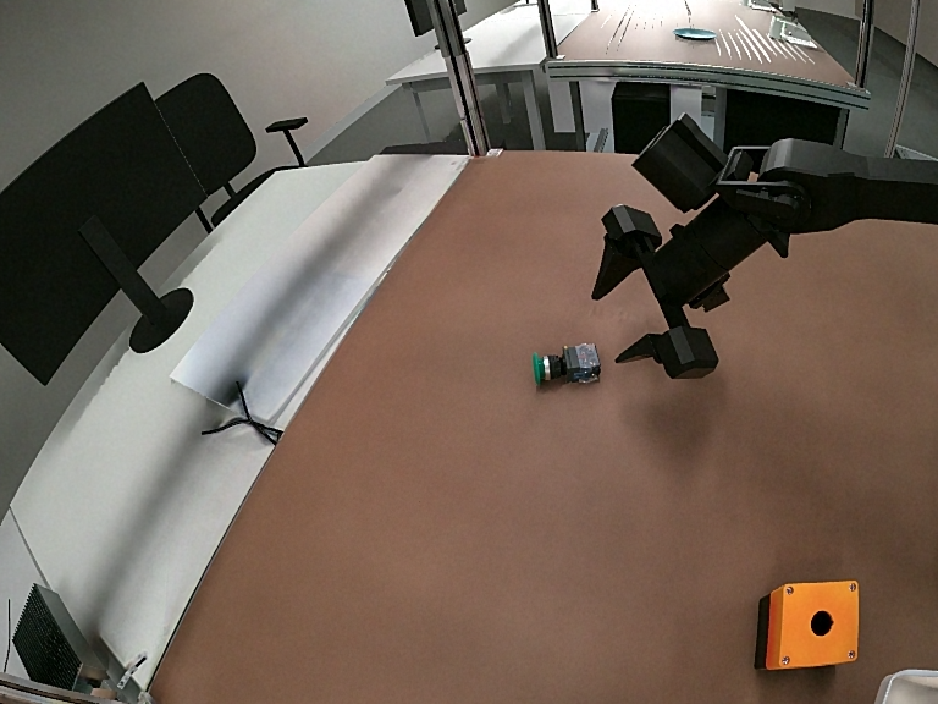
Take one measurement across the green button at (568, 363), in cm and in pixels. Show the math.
Real span: about 7.8 cm
Opposite edges: (532, 365), (599, 362)
Span in the image = sqrt((599 - 532)^2 + (365 - 362)^2) = 67 px
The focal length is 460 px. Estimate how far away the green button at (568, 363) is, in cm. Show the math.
Depth = focal length * real span / span in the image = 460 * 7.8 / 67 = 53.6 cm
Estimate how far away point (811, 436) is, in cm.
41.3
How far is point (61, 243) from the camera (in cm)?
64.1
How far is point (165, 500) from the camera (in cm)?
57.1
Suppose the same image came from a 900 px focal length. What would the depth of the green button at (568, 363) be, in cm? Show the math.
Depth = focal length * real span / span in the image = 900 * 7.8 / 67 = 104.8 cm
